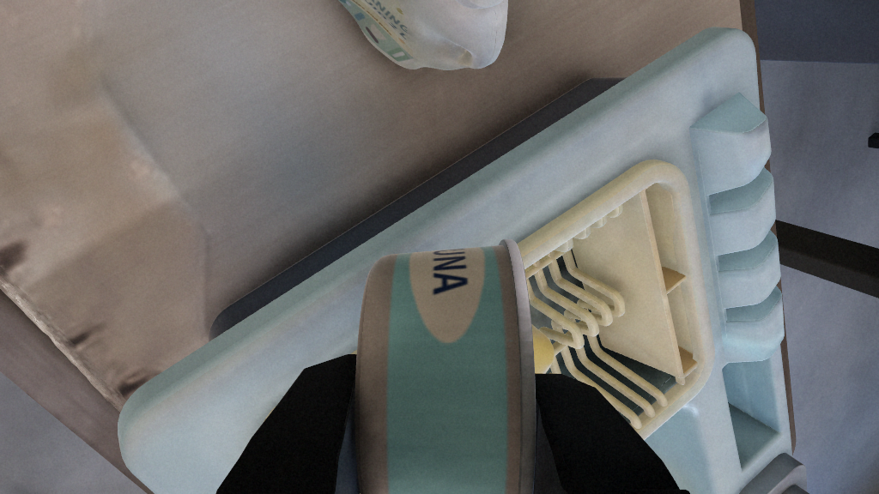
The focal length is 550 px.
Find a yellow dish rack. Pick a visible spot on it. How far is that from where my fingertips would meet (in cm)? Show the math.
Where the fingertips would meet: pixel (444, 410), depth ≈ 11.8 cm
Yellow dish rack: pixel (623, 268), depth ≈ 23.6 cm
Forward = object depth − fingertip depth = 23.6 − 11.8 = 11.8 cm
Right of the fingertips ≈ 7.8 cm
Down from the fingertips ≈ -2.6 cm
Total distance = √(forward² + right² + down²) = √(11.8² + 7.8² + (-2.6)²) = 14.4 cm
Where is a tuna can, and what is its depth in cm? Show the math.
Location: (446, 437)
Edge pixels: (356, 369), (519, 369)
Span in pixels = 519 − 356 = 163 px
Real span ≈ 3.0 cm
Distance from the camera = focal length × real span ÷ span in pixels = 550 × 3.0 ÷ 163 = 10.1 cm
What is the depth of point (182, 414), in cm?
15.3
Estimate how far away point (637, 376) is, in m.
0.265
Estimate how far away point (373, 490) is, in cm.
10.2
